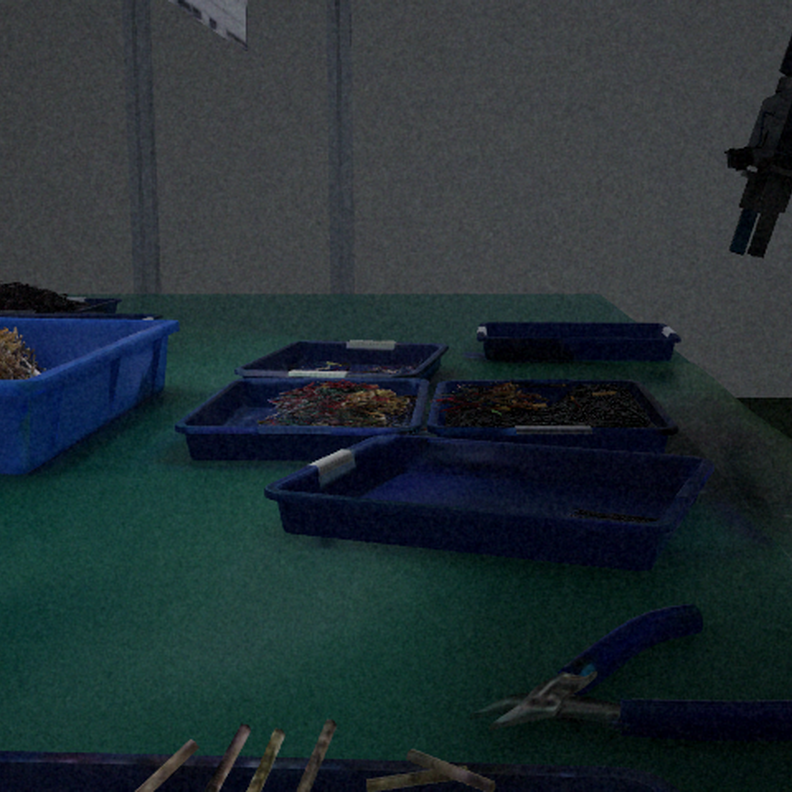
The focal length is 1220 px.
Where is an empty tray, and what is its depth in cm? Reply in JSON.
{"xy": [619, 348], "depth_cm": 130.1}
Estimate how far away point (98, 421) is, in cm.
92.9
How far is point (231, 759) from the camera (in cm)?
33.2
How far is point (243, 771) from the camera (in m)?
0.331
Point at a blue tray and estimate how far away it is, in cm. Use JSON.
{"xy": [522, 489], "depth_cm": 73.5}
